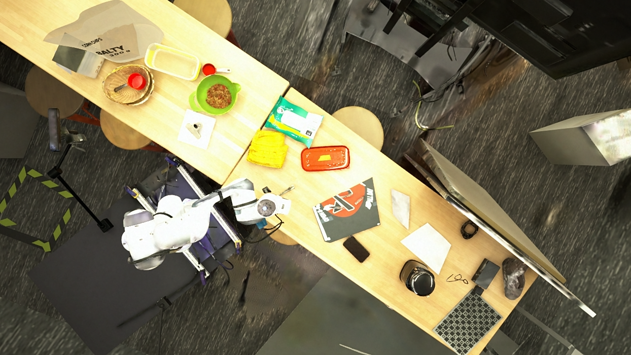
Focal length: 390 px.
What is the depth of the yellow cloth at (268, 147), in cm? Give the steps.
True size ≈ 17.9 cm
Edge pixels: (250, 143), (287, 152)
Size in the image = √((287 - 250)² + (152 - 143)²) = 38 px
Distance from the camera = focal length · true size / size in the image = 390 · 17.9 / 38 = 183.7 cm
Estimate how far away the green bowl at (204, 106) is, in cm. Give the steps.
True size ≈ 19.5 cm
Edge pixels: (196, 88), (236, 103)
Size in the image = √((236 - 196)² + (103 - 88)²) = 43 px
Distance from the camera = focal length · true size / size in the image = 390 · 19.5 / 43 = 176.9 cm
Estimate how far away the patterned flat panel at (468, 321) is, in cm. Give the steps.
True size ≈ 28.9 cm
Edge pixels: (447, 344), (487, 302)
Size in the image = √((487 - 447)² + (344 - 302)²) = 58 px
Distance from the camera = focal length · true size / size in the image = 390 · 28.9 / 58 = 194.3 cm
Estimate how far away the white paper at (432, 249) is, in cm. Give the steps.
True size ≈ 20.6 cm
Edge pixels: (413, 232), (444, 259)
Size in the image = √((444 - 413)² + (259 - 232)²) = 41 px
Distance from the camera = focal length · true size / size in the image = 390 · 20.6 / 41 = 196.0 cm
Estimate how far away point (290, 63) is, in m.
2.843
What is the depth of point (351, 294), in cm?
295.4
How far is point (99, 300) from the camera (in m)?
2.132
